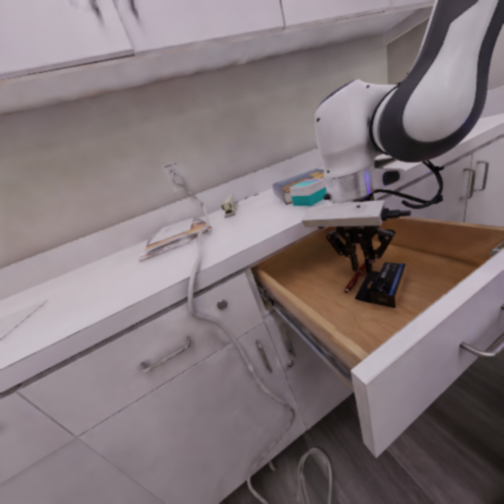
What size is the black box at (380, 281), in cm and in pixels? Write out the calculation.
Actual size ≈ 7.7 cm
Endpoints: (366, 276), (401, 288)
Apparent size = √((401 − 366)² + (288 − 276)²) = 37 px
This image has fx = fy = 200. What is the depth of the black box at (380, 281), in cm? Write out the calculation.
Depth = focal length × actual size ÷ apparent size = 200 × 7.7 ÷ 37 = 41.6 cm
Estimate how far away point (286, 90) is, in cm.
98.3
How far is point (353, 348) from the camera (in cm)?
25.5
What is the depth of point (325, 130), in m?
0.340
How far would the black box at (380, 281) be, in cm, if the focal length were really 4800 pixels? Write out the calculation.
Depth = focal length × actual size ÷ apparent size = 4800 × 7.7 ÷ 37 = 998.9 cm
